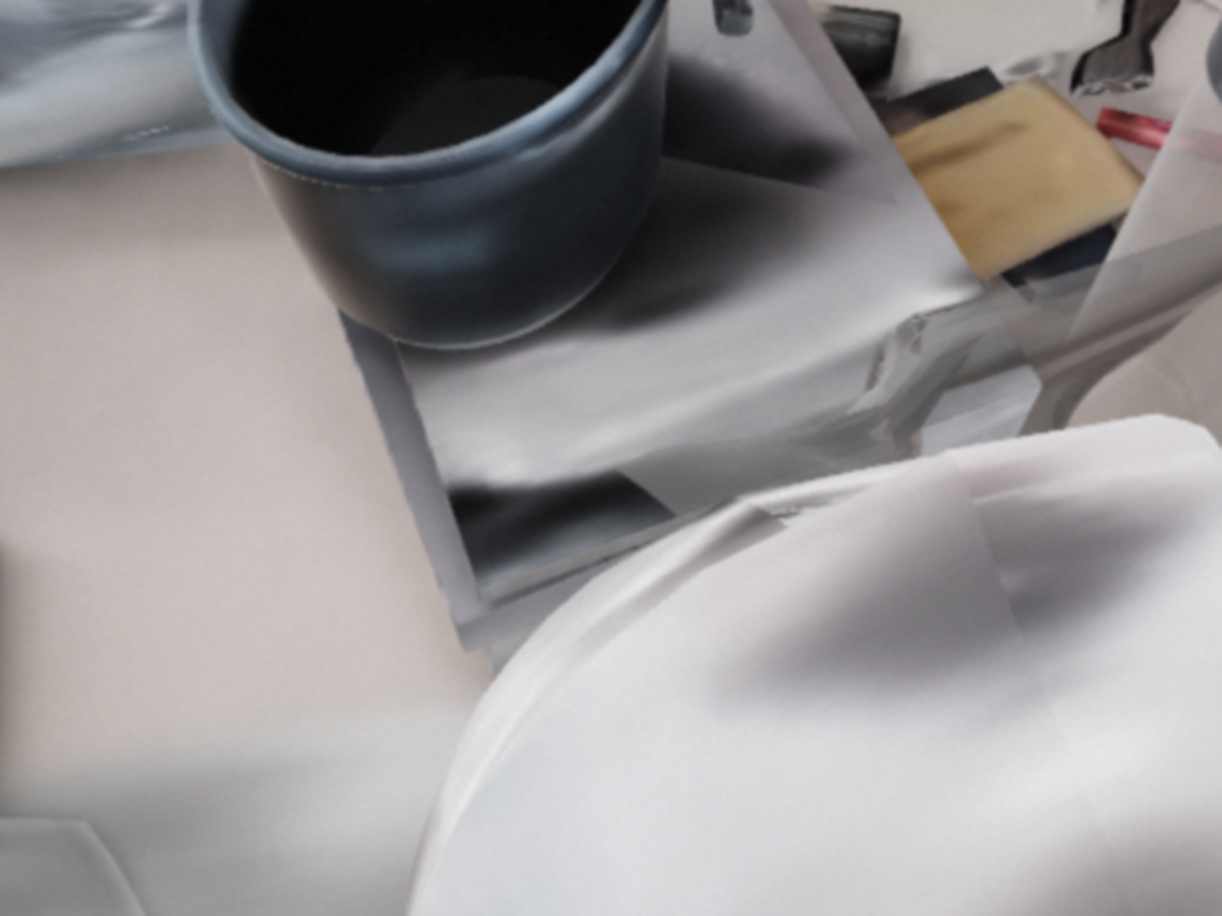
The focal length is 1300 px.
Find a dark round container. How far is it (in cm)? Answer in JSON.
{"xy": [510, 46], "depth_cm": 47.5}
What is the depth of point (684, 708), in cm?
18.8
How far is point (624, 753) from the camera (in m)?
0.191
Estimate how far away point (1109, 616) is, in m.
0.178
